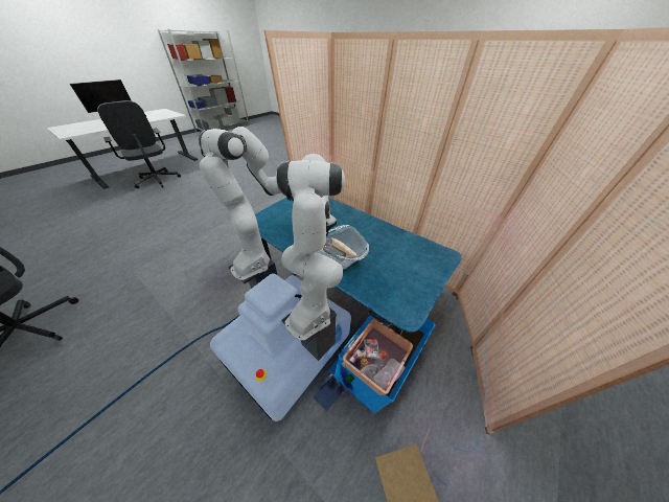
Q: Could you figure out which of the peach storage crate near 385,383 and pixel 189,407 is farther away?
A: pixel 189,407
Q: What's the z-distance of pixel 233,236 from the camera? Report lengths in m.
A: 2.63
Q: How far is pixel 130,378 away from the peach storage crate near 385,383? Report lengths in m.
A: 1.69
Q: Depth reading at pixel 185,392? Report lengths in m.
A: 1.47
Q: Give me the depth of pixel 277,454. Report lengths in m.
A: 1.26
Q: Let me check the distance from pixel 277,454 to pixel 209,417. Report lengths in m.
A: 0.47
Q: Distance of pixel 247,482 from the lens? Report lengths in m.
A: 1.18
